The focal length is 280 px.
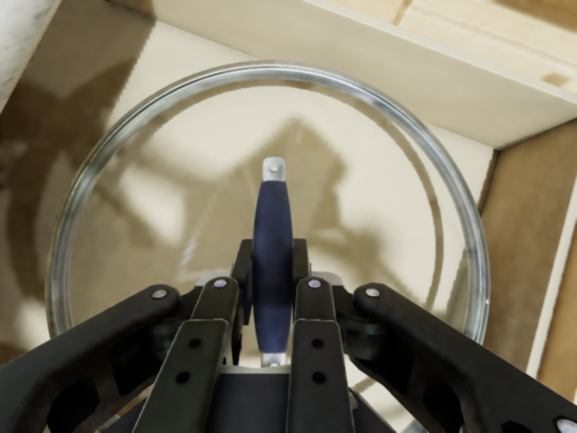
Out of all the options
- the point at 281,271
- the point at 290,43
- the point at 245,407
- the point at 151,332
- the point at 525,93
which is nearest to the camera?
the point at 245,407

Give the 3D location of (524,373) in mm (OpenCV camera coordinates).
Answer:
(51, 34, 60)

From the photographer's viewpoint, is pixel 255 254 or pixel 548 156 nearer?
pixel 255 254

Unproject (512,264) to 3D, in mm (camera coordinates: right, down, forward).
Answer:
(170, 36, 209)

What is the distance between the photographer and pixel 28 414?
0.054 meters

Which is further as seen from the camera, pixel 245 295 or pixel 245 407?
pixel 245 295

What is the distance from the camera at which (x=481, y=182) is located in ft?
0.881

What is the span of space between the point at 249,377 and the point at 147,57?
31.1 centimetres

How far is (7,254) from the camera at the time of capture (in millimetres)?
246

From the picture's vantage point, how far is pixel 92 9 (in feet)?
0.901

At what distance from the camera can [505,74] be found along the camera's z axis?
7.58 inches

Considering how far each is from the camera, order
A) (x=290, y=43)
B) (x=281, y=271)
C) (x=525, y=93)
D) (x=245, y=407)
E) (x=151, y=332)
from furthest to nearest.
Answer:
(x=290, y=43) > (x=525, y=93) > (x=281, y=271) > (x=151, y=332) > (x=245, y=407)

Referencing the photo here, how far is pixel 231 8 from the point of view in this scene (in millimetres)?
225

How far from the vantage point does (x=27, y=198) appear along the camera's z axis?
252 millimetres

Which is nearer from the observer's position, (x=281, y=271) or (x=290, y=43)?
(x=281, y=271)

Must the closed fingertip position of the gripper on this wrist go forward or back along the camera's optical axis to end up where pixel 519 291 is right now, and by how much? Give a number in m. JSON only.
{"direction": "forward", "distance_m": 0.056}

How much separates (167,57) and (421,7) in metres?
0.235

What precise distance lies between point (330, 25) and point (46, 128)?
0.883 feet

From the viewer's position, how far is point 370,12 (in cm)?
25.7

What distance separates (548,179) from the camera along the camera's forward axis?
207 millimetres

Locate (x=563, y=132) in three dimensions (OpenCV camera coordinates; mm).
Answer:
(208, -63, 209)

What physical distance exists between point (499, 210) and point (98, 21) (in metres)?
0.419

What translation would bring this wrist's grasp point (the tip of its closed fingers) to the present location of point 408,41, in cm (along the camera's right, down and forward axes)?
(9.1, -14.3, 5.4)

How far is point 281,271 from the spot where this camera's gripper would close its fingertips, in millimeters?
22

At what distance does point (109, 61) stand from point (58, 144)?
0.308ft

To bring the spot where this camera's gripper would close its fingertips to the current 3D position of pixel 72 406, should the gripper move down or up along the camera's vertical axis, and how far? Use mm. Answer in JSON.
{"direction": "down", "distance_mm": 30}
